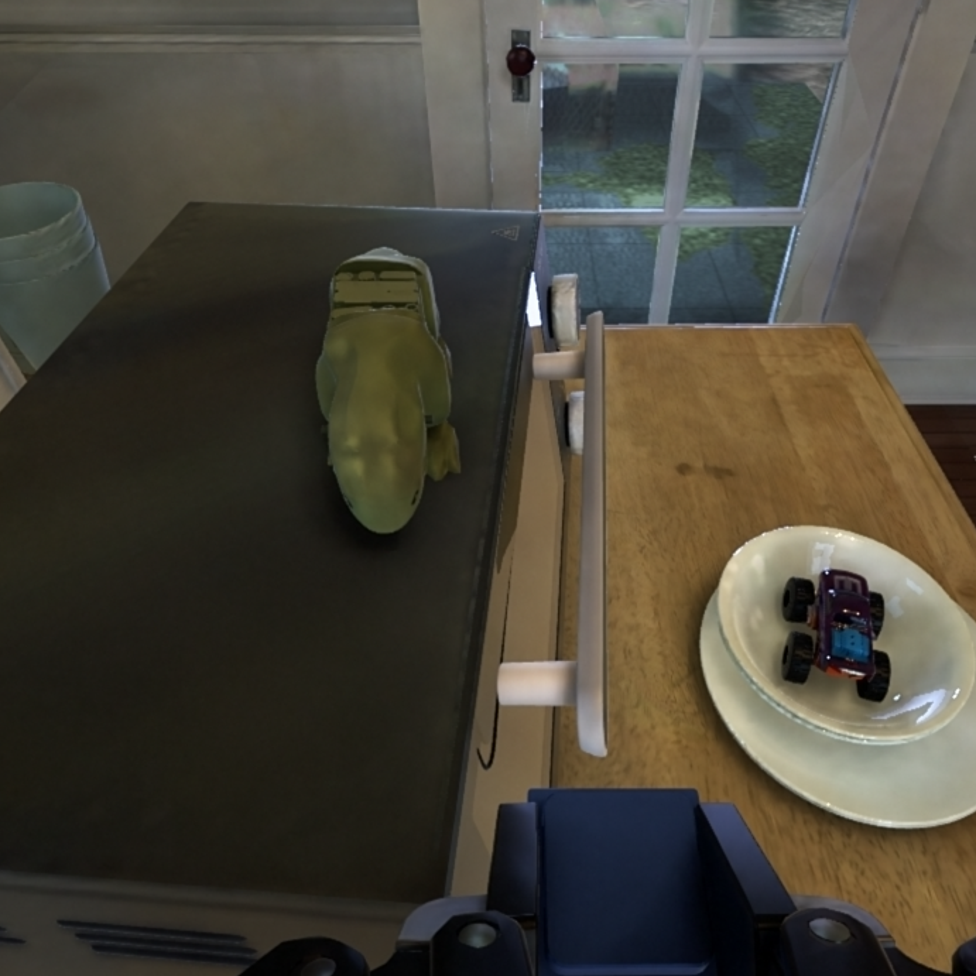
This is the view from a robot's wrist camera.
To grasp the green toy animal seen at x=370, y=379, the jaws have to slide left.
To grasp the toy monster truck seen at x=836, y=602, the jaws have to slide right.
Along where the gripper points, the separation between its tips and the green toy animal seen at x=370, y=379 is 9.4 centimeters.
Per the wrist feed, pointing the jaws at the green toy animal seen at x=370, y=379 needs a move up.
